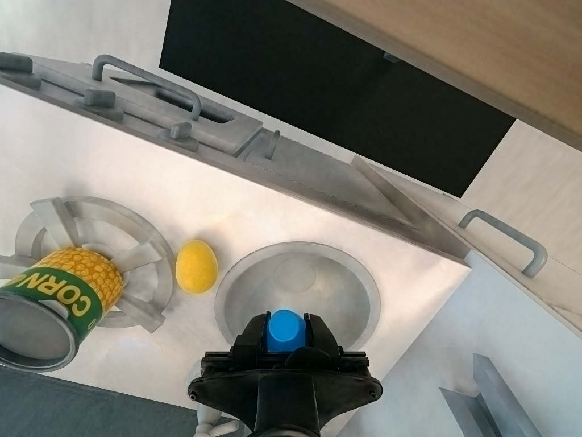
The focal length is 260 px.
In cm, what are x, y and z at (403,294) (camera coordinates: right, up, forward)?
(10.6, -7.1, 24.9)

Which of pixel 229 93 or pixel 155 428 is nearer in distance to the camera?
pixel 155 428

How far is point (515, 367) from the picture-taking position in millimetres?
180

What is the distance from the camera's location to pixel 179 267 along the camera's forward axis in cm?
20.2

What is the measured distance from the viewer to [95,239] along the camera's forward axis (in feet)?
0.722

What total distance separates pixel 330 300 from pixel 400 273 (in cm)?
9.8

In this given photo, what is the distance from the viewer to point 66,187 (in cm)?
20.5

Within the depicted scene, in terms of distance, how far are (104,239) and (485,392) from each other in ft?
1.003

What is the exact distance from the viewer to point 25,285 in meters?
0.160

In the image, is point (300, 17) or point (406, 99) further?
point (406, 99)

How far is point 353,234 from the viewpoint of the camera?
0.731ft

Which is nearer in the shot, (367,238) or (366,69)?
(367,238)

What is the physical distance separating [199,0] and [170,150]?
547 millimetres

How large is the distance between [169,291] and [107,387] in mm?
175

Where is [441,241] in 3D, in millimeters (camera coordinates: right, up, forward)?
(163, -25, 287)

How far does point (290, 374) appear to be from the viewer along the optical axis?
5.37 inches

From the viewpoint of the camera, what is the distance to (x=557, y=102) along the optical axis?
102 millimetres
